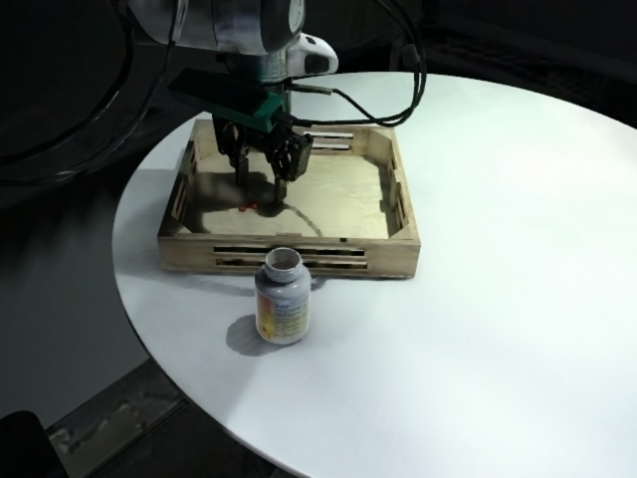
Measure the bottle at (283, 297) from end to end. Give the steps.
Actual size ≈ 10.1 cm
Opposite edges: (283, 248), (283, 344)
Size in the image = 344 − 248 = 96 px
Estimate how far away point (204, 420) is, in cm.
172.3
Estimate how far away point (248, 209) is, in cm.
77.3
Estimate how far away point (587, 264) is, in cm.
72.3
